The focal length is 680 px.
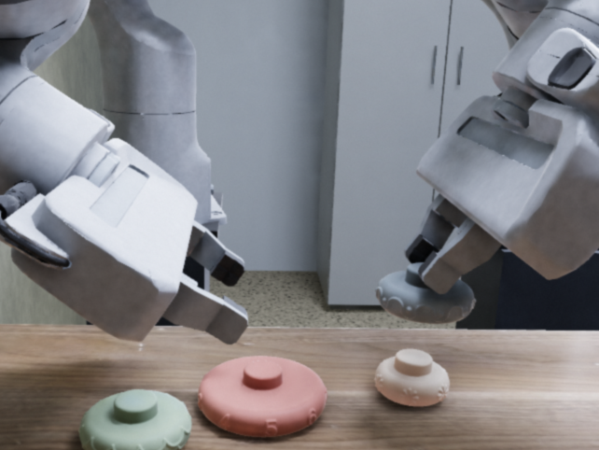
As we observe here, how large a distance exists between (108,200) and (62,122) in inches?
1.83

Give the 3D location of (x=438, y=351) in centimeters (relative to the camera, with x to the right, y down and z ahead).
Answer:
(11.1, 10.2, 55.0)

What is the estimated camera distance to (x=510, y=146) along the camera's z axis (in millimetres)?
393

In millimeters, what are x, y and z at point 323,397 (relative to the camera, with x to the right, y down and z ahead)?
(16, 113, 446)

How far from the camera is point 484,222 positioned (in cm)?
35.7

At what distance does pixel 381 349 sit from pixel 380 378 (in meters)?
0.075

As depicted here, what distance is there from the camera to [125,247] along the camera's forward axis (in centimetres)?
30.7

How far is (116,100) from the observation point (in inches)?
30.09

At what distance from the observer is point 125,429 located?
1.287ft

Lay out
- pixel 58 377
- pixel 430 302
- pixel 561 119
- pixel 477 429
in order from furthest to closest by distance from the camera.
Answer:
1. pixel 58 377
2. pixel 477 429
3. pixel 430 302
4. pixel 561 119

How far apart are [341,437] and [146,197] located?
19.1 centimetres

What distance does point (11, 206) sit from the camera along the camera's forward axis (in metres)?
0.301

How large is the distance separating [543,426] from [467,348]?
11.4cm

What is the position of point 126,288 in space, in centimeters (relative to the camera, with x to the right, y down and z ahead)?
(-7.7, 2.8, 30.0)

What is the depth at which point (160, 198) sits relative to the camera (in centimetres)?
42.2

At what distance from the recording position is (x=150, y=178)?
17.80 inches

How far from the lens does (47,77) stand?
2.075m

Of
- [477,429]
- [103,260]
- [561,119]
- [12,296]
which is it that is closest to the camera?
[103,260]

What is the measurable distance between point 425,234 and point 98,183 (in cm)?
21.0

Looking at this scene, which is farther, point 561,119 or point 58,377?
point 58,377

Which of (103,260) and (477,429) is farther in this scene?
(477,429)

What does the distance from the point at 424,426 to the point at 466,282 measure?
53.8cm

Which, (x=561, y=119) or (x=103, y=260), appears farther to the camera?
(x=561, y=119)
